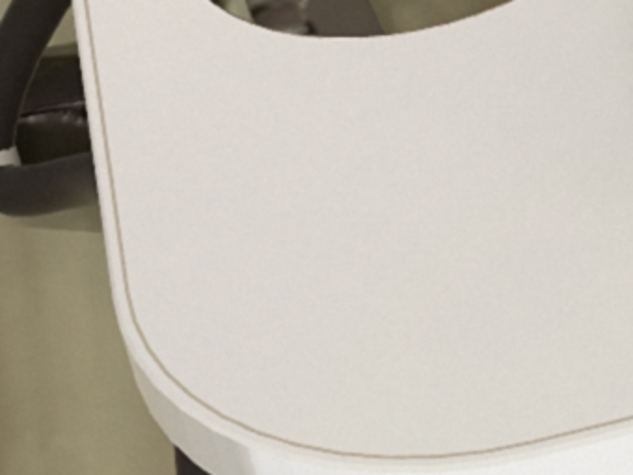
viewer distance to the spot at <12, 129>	96 cm
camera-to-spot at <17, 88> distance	95 cm
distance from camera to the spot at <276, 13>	98 cm
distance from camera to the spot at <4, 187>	95 cm
